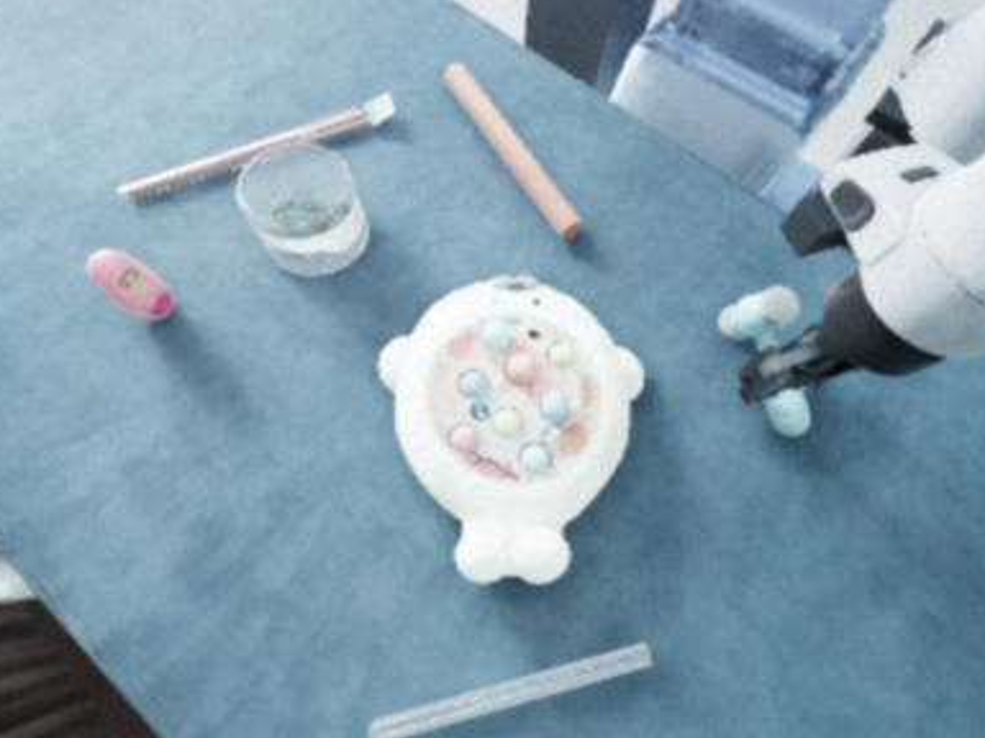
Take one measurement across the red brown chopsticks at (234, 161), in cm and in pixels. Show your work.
Physical size ≈ 27.8 cm
Opposite edges: (123, 200), (391, 106)
Size in the image = √((391 - 123)² + (200 - 106)²) = 284 px
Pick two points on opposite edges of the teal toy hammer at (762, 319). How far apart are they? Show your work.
Physical size ≈ 7.1 cm
Opposite edges: (727, 338), (798, 302)
Size in the image = √((798 - 727)² + (338 - 302)²) = 80 px
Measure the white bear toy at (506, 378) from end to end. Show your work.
Physical size ≈ 21.5 cm
Opposite edges: (463, 287), (573, 517)
Size in the image = √((573 - 463)² + (517 - 287)²) = 255 px
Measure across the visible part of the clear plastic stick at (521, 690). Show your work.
Physical size ≈ 20.3 cm
Opposite edges: (369, 734), (650, 653)
Size in the image = √((650 - 369)² + (734 - 653)²) = 292 px
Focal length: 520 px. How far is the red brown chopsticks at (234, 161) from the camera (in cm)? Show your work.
Depth = focal length × physical size / size in the image = 520 × 27.8 / 284 = 50.9 cm
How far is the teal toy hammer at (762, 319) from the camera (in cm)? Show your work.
Depth = focal length × physical size / size in the image = 520 × 7.1 / 80 = 46.1 cm
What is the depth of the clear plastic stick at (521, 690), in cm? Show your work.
Depth = focal length × physical size / size in the image = 520 × 20.3 / 292 = 36.2 cm
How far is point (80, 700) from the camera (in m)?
0.463
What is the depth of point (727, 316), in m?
0.482
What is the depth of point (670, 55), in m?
0.703
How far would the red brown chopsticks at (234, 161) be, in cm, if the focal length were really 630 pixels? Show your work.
Depth = focal length × physical size / size in the image = 630 × 27.8 / 284 = 61.7 cm
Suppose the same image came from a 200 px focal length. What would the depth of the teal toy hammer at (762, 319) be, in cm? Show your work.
Depth = focal length × physical size / size in the image = 200 × 7.1 / 80 = 17.8 cm
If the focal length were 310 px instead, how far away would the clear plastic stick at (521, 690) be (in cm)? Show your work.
Depth = focal length × physical size / size in the image = 310 × 20.3 / 292 = 21.6 cm
